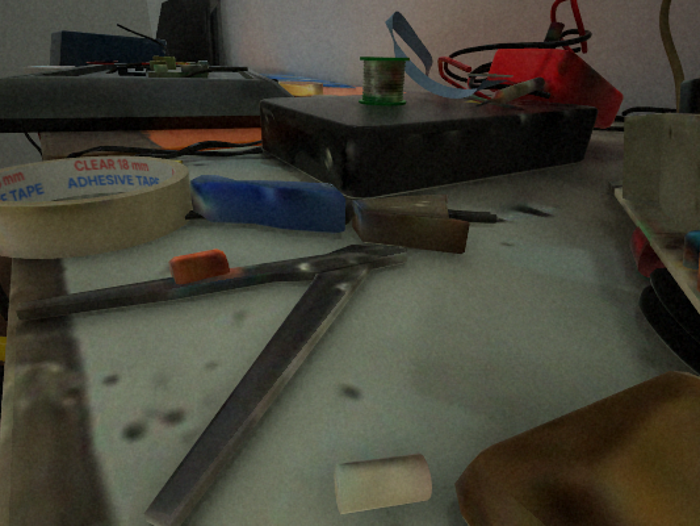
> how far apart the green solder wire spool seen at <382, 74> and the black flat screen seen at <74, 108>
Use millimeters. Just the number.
285
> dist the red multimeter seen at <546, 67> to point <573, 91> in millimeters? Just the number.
29
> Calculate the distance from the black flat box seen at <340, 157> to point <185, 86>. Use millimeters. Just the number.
280
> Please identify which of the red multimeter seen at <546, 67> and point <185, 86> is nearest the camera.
red multimeter seen at <546, 67>
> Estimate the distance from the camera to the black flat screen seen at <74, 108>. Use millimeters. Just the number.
357
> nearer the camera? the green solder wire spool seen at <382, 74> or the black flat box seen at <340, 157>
black flat box
